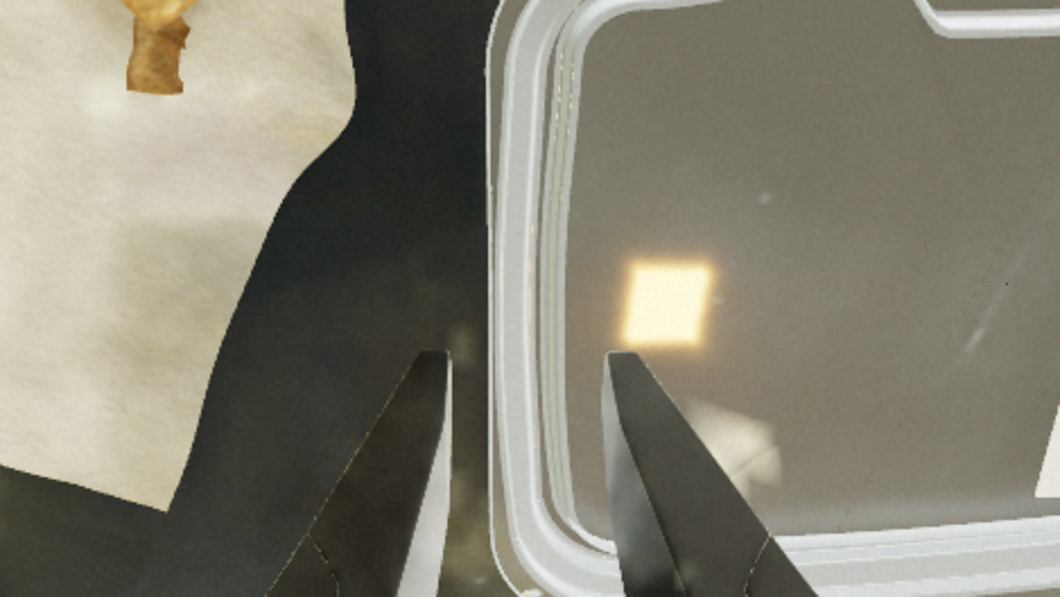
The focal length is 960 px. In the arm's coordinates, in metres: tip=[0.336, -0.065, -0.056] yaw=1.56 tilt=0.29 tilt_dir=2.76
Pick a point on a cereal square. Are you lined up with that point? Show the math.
Cereal square: at (154, 57)
Spot straight below the gripper: (507, 304)
Gap right in the picture ≈ -0.048 m
Gap up in the picture ≈ 0.040 m
Picture right, in the arm's axes = (cos(yaw), sin(yaw)) = (cos(1.56), sin(1.56)) = (0.011, 1.000)
Picture up, in the arm's axes = (-sin(yaw), cos(yaw)) = (-1.000, 0.011)
Move = gap right · picture right + gap up · picture up = -0.048 · (0.011, 1.000) + 0.040 · (-1.000, 0.011) = (-0.041, -0.048) m
Target = tip + move = (0.336, -0.065) + (-0.041, -0.048) = (0.295, -0.113) m
Distance to move = √((-0.041)² + (-0.048)²) = 0.063 m
Lined up (within 0.02 m)? 0.063 ≥ 0.02, so no
